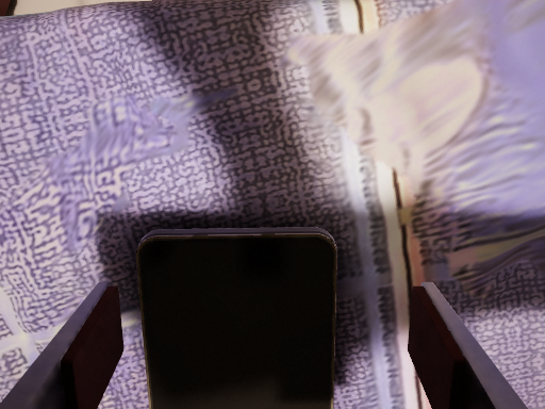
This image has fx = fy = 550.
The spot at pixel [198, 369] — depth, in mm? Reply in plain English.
The range from the camera to the spot at pixel [198, 369] is 223 mm.

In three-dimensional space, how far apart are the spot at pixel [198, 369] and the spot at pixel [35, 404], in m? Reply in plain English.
The straight-line distance between the spot at pixel [198, 369] and the spot at pixel [35, 404] is 0.109 m.

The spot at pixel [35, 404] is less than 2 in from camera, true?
No

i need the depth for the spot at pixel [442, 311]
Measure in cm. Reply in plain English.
The spot at pixel [442, 311] sits 15.5 cm from the camera.

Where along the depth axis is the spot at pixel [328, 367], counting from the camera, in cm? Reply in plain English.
From where the picture was taken, the spot at pixel [328, 367] is about 22.4 cm away.

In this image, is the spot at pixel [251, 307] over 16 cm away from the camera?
Yes

